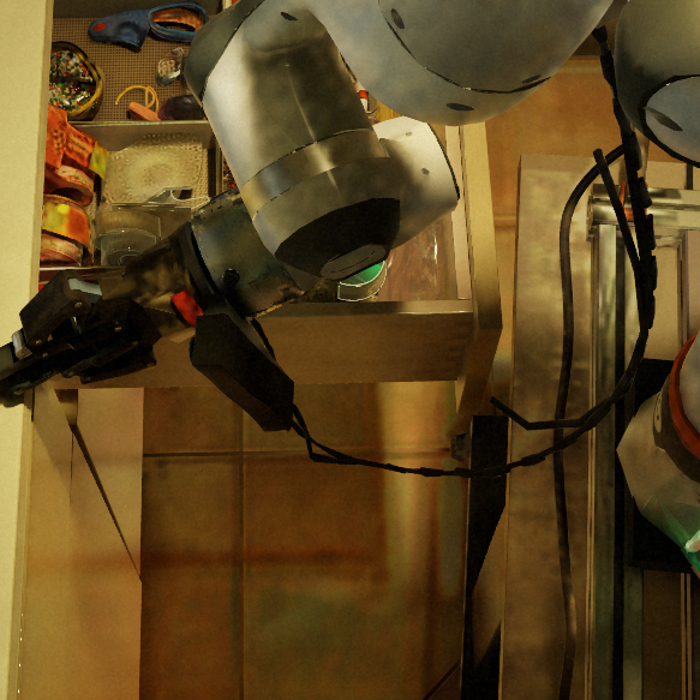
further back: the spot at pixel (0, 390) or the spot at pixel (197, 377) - the spot at pixel (197, 377)
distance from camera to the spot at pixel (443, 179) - 1.00 m
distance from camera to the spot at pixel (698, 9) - 0.56 m
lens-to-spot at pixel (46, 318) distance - 1.02 m
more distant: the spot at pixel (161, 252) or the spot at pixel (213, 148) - the spot at pixel (213, 148)
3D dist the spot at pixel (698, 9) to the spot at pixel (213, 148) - 0.91 m
